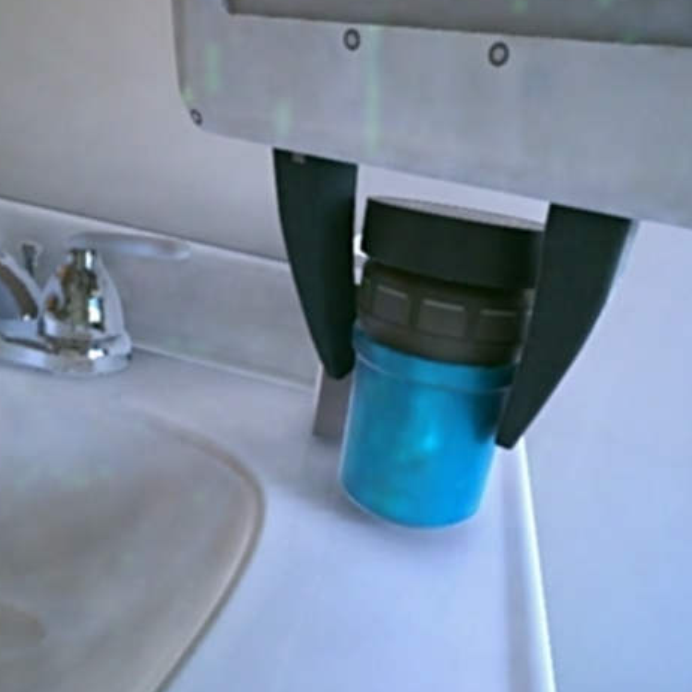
### Would you say the spot at pixel column 544, row 332 is behind the spot at pixel column 189, row 103, depth-wise, from the camera's view? Reply YES or NO.
NO

### Would you say the spot at pixel column 507, row 244 is behind the spot at pixel column 659, row 612, depth-wise, from the camera's view? Reply YES or NO.
NO

### Would you say the spot at pixel column 685, row 112 is behind the spot at pixel column 443, row 340, depth-wise, from the camera's view? Reply YES or NO.
NO

### What distance is the spot at pixel column 408, row 209 from the camera at, in centimeters? Just the number.
19.4

### What's the distance between the spot at pixel column 659, row 612 and the spot at pixel column 189, row 103, in centimeters? Just the number.
41.5

### Please estimate how far the spot at pixel column 507, row 244 lies from the spot at pixel column 443, row 340. [centimeters] Just the number.
3.8

### In the actual world, the spot at pixel column 544, row 332 is how far from the spot at pixel column 408, row 209, in centimeters? Just the number.
6.0

